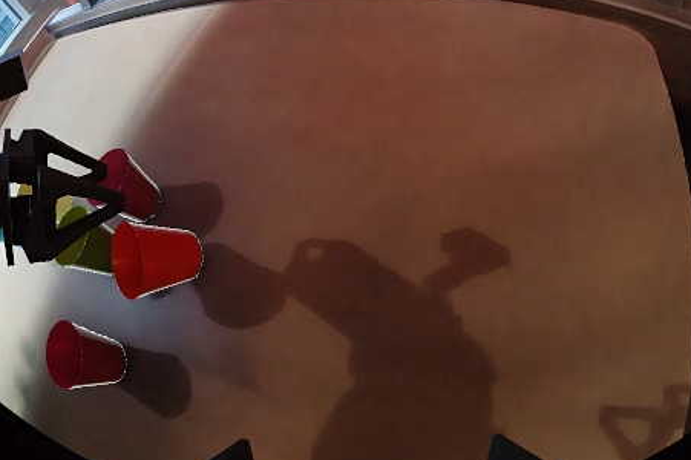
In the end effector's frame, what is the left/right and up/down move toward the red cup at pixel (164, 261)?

The offset is 19.2 centimetres left and 0.9 centimetres up.

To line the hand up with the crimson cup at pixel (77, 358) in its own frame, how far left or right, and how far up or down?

To line the gripper up with the crimson cup at pixel (77, 358) in its own frame, it should move 34.7 centimetres left and 12.1 centimetres down.

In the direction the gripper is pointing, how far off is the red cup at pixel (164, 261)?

I'd say 20.1 centimetres.

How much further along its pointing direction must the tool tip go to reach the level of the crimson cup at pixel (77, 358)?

The crimson cup at pixel (77, 358): 18.9 centimetres.

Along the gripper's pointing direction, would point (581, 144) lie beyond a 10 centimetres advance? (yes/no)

Yes.

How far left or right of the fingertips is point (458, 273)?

8.6 centimetres right, approximately.

